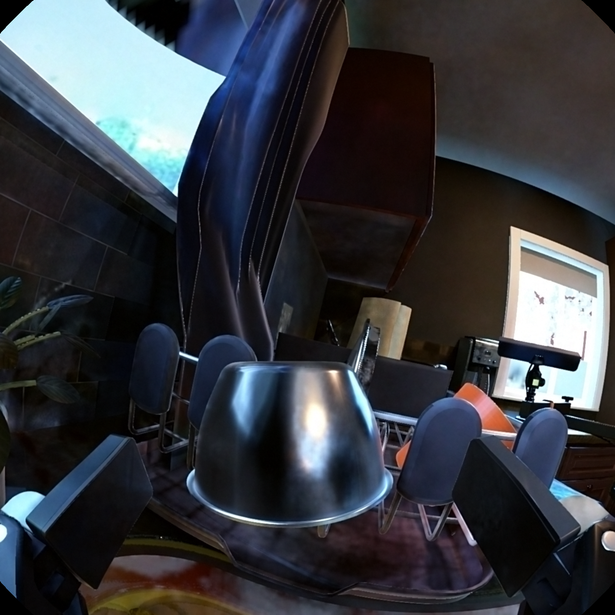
what depth is the potted plant near (12, 351) at
(Unit: cm) Just the number.
8.2
Looking at this photo, what's the depth of the surface at (479, 442) (cm)? Just the number.
5.4
Need depth of the surface at (459, 396) from the camera. (Unit: cm) Just the number.
18.9
which of the surface at (460, 134) and the steel bowl near (283, 476) does the camera see from farther away
surface at (460, 134)
How far away from the viewer does the surface at (363, 556) sit (cm)? Just the number.
14.3
Depth reading at the surface at (505, 57) (cm)? Just the number.
69.2
What distance separates the surface at (89, 351) from the camera (cm)? Just the number.
17.7
